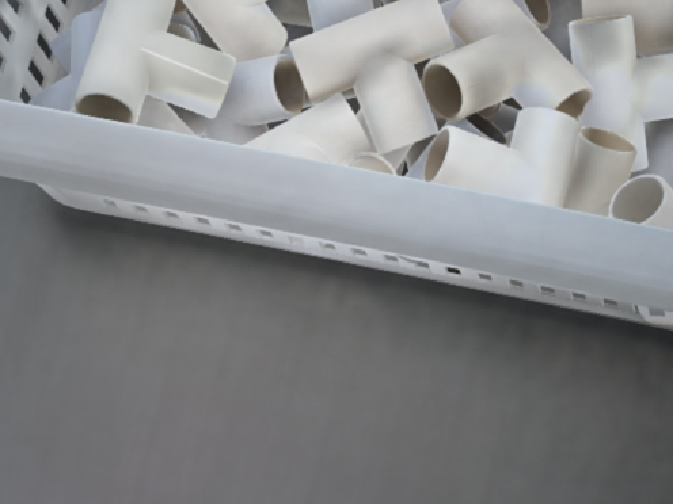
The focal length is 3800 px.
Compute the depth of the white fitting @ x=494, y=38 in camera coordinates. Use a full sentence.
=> The white fitting @ x=494, y=38 appears at a camera distance of 1058 mm.
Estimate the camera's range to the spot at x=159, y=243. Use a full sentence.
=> The distance between the lens and the spot at x=159, y=243 is 1099 mm.
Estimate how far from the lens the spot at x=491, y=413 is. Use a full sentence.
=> From the viewpoint of this photo, the spot at x=491, y=413 is 1072 mm away.
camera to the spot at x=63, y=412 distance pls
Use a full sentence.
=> The estimated depth of the spot at x=63, y=412 from the camera is 1078 mm.
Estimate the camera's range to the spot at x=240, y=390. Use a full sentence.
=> From the viewpoint of this photo, the spot at x=240, y=390 is 1078 mm away.
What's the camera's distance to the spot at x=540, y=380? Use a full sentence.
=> The distance from the camera to the spot at x=540, y=380 comes out to 1075 mm.
